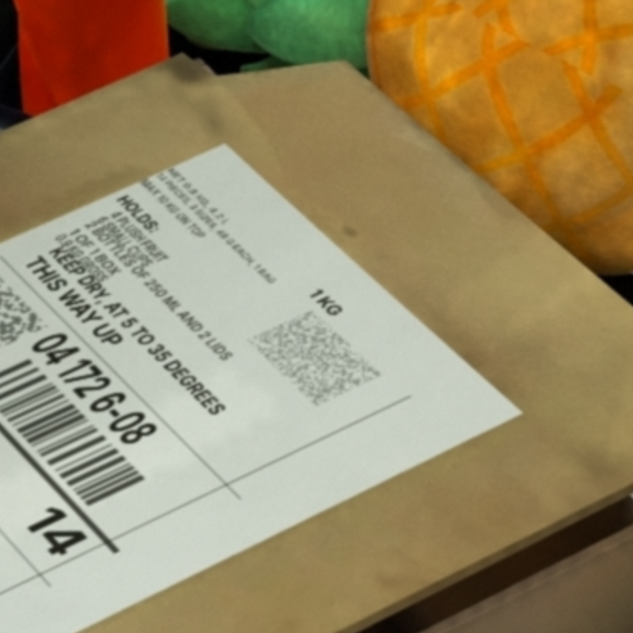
### From the spot at pixel (113, 470), how far is the spot at pixel (248, 161)? Answer in m.
0.092

### From the spot at pixel (245, 300), how far is the spot at pixel (355, 129)? Answer in m.
0.056

### From the spot at pixel (295, 353), how far is the spot at pixel (46, 564)? Answer in m.
0.069

### Work out how far the spot at pixel (46, 564) is from the camera's viewpoint. Answer in m.
0.700

### What's the depth of the spot at pixel (248, 161) in this frame? Answer in m.
0.785

### How far back from the lens is the spot at pixel (295, 353)? Answer in m.
0.740

